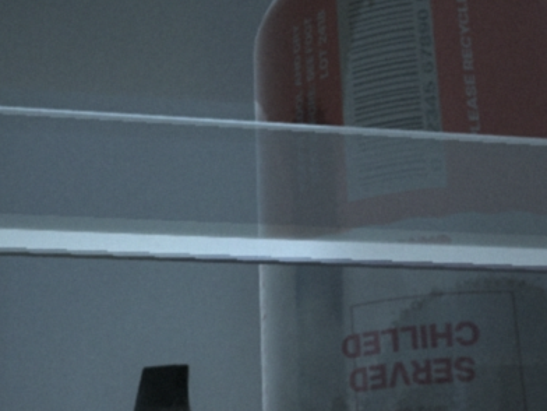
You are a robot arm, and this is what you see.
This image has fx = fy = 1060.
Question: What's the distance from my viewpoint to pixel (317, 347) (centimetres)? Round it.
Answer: About 16cm.

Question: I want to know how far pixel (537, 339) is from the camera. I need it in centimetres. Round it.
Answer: About 16cm.

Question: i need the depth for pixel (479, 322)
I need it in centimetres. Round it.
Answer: About 16cm.

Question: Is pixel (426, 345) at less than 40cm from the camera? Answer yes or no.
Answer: Yes.

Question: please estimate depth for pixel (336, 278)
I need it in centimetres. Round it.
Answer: About 17cm.

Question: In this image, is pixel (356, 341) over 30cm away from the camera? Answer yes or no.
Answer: No.

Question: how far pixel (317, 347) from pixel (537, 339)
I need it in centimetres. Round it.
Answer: About 3cm.

